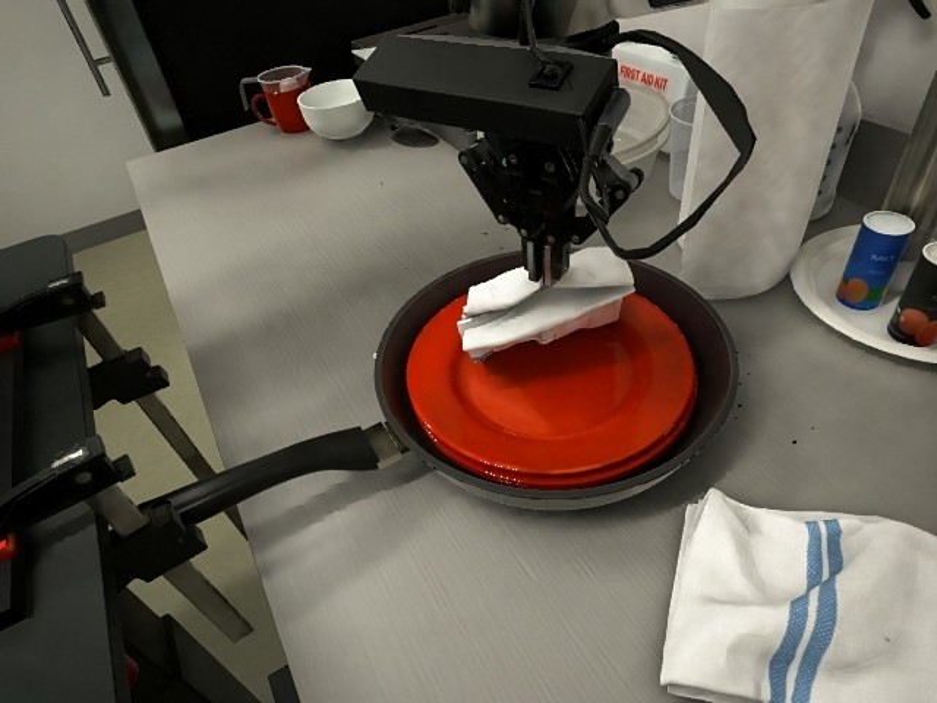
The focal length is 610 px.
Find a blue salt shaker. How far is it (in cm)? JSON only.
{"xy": [887, 240], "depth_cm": 55.1}
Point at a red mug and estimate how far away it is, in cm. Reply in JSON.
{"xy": [290, 123], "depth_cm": 108.8}
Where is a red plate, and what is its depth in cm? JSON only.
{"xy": [571, 478], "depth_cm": 46.5}
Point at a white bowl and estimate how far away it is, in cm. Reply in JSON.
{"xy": [340, 119], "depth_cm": 100.0}
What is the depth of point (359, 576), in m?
0.459
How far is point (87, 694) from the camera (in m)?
0.284
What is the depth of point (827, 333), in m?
0.592
